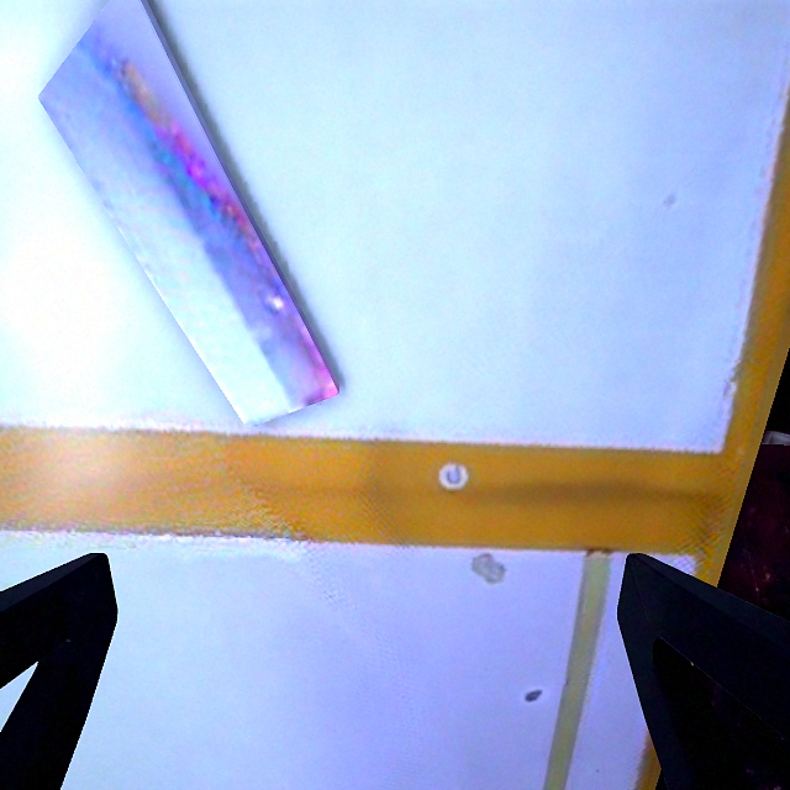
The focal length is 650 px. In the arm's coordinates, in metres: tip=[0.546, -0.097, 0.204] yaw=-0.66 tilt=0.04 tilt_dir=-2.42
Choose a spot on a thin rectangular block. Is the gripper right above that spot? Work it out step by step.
Thin rectangular block: at (151, 200)
Spot straight below the gripper: (379, 314)
Gap right in the image ≈ -0.081 m
Gap up in the image ≈ 0.044 m
Image right, in the arm's axes = (cos(yaw), sin(yaw)) = (cos(-0.66), sin(-0.66)) = (0.790, -0.613)
Image up, in the arm's axes = (-sin(yaw), cos(yaw)) = (0.613, 0.790)
Move = gap right × image right + gap up × image up = -0.081 × (0.790, -0.613) + 0.044 × (0.613, 0.790) = (-0.037, 0.084) m
Goal = tip + move = (0.546, -0.097) + (-0.037, 0.084) = (0.509, -0.013) m
Distance to move = √((-0.037)² + 0.084²) = 0.092 m
Lined up (within 0.02 m)? 0.092 ≥ 0.02, so no
